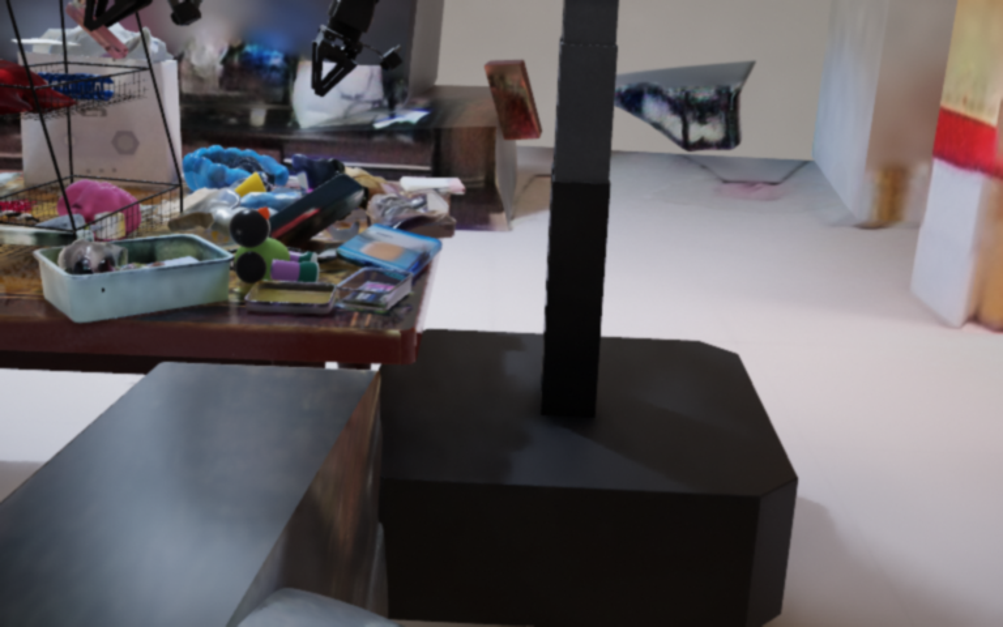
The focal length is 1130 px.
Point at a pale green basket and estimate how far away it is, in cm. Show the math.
Location: (92, 305)
Endpoints: (43, 287), (229, 267)
Size in the image = √((229 - 43)² + (287 - 267)²) = 187 px
True size ≈ 20.9 cm
Distance = focal length · true size / size in the image = 1130 · 20.9 / 187 = 126.3 cm
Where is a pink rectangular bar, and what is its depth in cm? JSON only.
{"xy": [71, 9], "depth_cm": 147.4}
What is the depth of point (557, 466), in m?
1.51
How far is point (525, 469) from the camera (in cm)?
149.8
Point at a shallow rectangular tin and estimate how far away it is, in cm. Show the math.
Location: (267, 299)
Endpoints: (246, 295), (336, 298)
Size in the image = √((336 - 246)² + (298 - 295)²) = 90 px
True size ≈ 10.3 cm
Distance = focal length · true size / size in the image = 1130 · 10.3 / 90 = 129.3 cm
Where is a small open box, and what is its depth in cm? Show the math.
Location: (375, 291)
Endpoints: (338, 284), (407, 292)
Size in the image = √((407 - 338)² + (292 - 284)²) = 69 px
True size ≈ 8.4 cm
Distance = focal length · true size / size in the image = 1130 · 8.4 / 69 = 137.6 cm
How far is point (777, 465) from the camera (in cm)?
153.8
